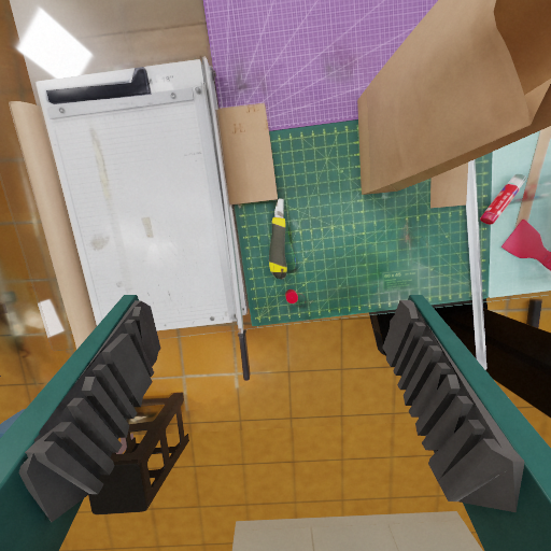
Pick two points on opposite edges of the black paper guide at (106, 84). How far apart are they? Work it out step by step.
True size ≈ 20.4 cm
Edges: (46, 91), (148, 80)
Apparent size = √((148 − 46)² + (91 − 80)²) = 103 px
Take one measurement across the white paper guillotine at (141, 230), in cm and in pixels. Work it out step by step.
True size ≈ 35.7 cm
Edges: (75, 240), (230, 217)
Apparent size = √((230 − 75)² + (240 − 217)²) = 157 px
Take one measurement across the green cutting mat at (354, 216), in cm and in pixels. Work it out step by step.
True size ≈ 46.1 cm
Edges: (237, 231), (432, 207)
Apparent size = √((432 − 237)² + (231 − 207)²) = 196 px
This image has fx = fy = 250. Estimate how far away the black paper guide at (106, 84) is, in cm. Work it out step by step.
Depth = focal length × true size ÷ apparent size = 250 × 20.4 ÷ 103 = 49.5 cm
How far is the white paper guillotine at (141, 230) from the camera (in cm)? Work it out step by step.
Depth = focal length × true size ÷ apparent size = 250 × 35.7 ÷ 157 = 56.8 cm
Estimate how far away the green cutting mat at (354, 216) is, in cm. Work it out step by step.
Depth = focal length × true size ÷ apparent size = 250 × 46.1 ÷ 196 = 58.8 cm
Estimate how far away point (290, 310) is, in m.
0.636
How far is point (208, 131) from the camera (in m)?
0.525
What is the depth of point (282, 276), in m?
0.598
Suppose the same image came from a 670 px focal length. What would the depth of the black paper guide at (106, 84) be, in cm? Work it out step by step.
Depth = focal length × true size ÷ apparent size = 670 × 20.4 ÷ 103 = 132.7 cm
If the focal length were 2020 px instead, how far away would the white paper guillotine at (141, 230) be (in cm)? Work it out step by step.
Depth = focal length × true size ÷ apparent size = 2020 × 35.7 ÷ 157 = 459.3 cm
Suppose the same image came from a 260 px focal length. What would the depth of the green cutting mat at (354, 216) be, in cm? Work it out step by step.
Depth = focal length × true size ÷ apparent size = 260 × 46.1 ÷ 196 = 61.2 cm
